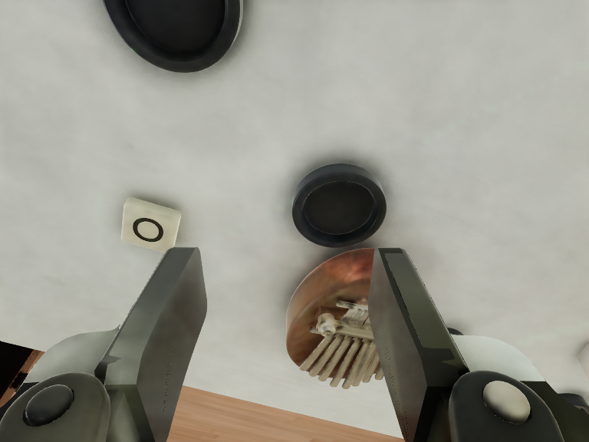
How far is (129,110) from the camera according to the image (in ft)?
0.338

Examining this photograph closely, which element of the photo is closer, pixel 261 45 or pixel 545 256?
pixel 261 45

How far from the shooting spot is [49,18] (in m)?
0.088

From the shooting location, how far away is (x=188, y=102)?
0.101m

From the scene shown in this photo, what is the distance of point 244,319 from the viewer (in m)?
0.166

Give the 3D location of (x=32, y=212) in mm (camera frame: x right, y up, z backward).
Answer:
(-96, 3, -128)

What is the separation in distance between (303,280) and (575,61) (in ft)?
0.363

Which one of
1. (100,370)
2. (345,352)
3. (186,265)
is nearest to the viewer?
(100,370)

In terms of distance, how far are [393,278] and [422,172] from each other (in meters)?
0.055

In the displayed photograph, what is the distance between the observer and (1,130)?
4.24 inches

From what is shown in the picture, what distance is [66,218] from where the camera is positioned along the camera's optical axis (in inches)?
5.08

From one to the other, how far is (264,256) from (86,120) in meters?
0.076

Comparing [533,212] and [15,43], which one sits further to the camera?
[533,212]

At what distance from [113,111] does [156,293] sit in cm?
6.5

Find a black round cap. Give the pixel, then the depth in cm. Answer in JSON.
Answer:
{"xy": [340, 193], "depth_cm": 11.5}

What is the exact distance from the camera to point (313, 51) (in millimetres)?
92

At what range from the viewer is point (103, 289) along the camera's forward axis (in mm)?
154

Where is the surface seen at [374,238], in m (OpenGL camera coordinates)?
(0.031, -0.007, -0.133)
